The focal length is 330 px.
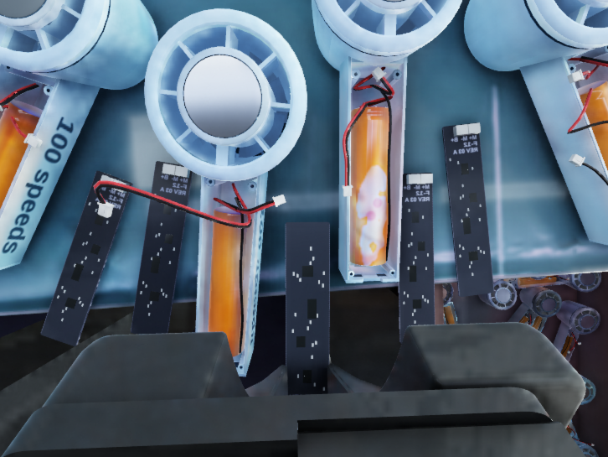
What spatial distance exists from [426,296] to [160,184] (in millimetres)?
157

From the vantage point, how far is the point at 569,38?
0.414 feet

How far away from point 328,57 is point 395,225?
8.9 centimetres

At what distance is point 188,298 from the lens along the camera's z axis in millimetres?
185

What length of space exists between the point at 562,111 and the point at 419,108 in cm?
6.5

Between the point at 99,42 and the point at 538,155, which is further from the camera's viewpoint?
the point at 538,155

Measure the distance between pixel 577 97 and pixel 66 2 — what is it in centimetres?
20.9

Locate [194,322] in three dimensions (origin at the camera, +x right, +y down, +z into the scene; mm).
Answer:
(-294, 253, 903)

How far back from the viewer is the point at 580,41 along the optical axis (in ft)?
0.415

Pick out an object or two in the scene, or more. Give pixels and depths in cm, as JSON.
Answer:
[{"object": "dark circuit board", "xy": [472, 271], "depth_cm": 18.4}, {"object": "blue fan housing", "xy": [208, 89], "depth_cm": 11.7}]

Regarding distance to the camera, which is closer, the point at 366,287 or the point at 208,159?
the point at 208,159

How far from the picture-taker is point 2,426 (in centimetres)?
32.4

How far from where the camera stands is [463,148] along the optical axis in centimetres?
18.1

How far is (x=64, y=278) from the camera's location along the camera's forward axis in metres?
0.181

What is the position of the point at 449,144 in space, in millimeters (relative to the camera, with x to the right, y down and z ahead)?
(79, -45, 181)

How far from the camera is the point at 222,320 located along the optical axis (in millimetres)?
161

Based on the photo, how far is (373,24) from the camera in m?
0.133

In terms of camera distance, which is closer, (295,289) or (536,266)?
(295,289)
